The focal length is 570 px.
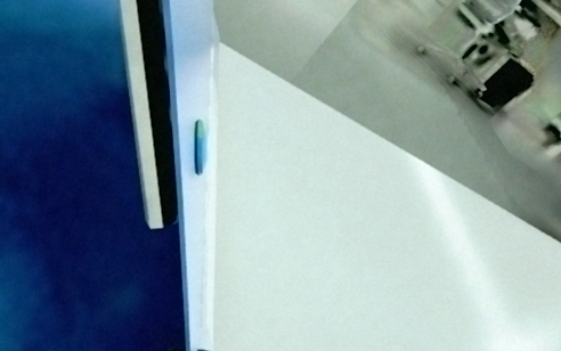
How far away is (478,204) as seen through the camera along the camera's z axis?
457 millimetres

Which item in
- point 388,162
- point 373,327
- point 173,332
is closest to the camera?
point 173,332

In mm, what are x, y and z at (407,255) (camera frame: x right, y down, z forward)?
(68, 44, 327)

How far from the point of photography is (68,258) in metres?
0.153

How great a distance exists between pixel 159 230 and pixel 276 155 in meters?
0.139

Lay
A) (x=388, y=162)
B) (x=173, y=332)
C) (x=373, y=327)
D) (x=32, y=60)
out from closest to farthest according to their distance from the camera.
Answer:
(x=173, y=332) → (x=32, y=60) → (x=373, y=327) → (x=388, y=162)

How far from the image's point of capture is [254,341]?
0.206m

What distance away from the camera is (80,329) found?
0.137 meters

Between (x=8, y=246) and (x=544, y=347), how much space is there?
316mm

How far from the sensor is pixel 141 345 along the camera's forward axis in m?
0.145

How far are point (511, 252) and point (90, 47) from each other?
32.4cm

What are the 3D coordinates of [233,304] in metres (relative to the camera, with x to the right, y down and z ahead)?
(-0.018, 0.049, 0.212)

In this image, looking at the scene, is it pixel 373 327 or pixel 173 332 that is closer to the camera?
pixel 173 332

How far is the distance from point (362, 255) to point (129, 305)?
16.5 cm

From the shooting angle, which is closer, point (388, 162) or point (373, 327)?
point (373, 327)

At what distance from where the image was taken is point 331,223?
0.299m

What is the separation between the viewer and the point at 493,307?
0.348m

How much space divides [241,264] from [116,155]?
68mm

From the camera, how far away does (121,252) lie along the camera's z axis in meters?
0.166

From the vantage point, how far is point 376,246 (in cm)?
31.2

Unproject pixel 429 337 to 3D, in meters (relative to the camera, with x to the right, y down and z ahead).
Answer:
(0.069, 0.077, 0.282)

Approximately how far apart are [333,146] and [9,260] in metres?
0.254

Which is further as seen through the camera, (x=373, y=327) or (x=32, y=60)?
(x=373, y=327)
